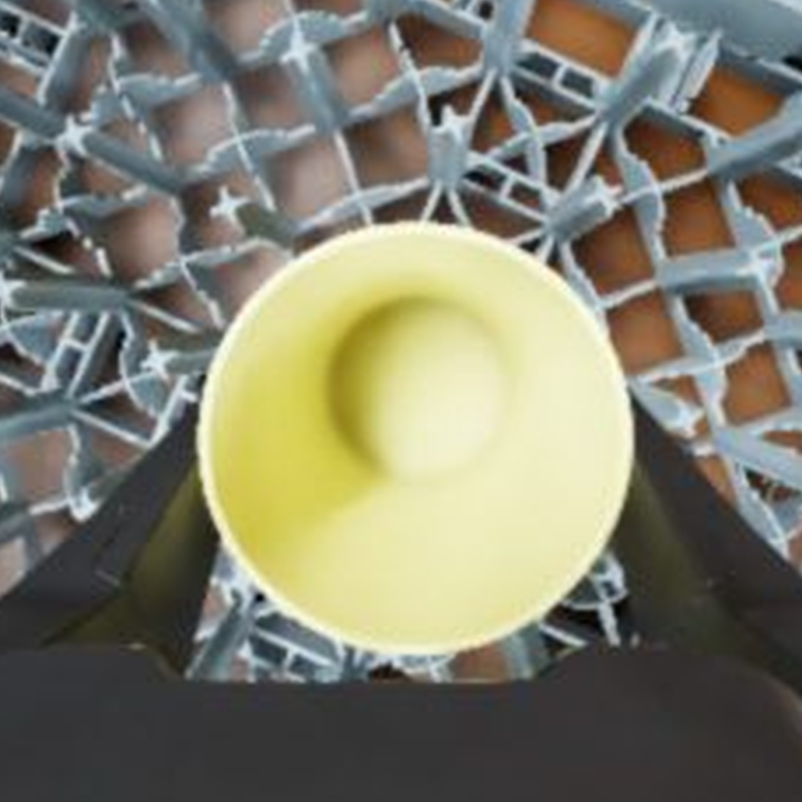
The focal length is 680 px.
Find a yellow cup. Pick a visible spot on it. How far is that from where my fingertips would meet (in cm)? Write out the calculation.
Where the fingertips would meet: at (411, 391), depth ≈ 14.5 cm
Yellow cup: at (330, 464), depth ≈ 17.9 cm
Forward = object depth - fingertip depth = 17.9 - 14.5 = 3.4 cm
Right of the fingertips ≈ -2.2 cm
Down from the fingertips ≈ 2.3 cm
Distance = √(forward² + right² + down²) = √(3.4² + (-2.2)² + 2.3²) = 4.7 cm
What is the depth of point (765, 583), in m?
0.10
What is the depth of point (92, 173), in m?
0.30
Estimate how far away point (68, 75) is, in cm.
29.7
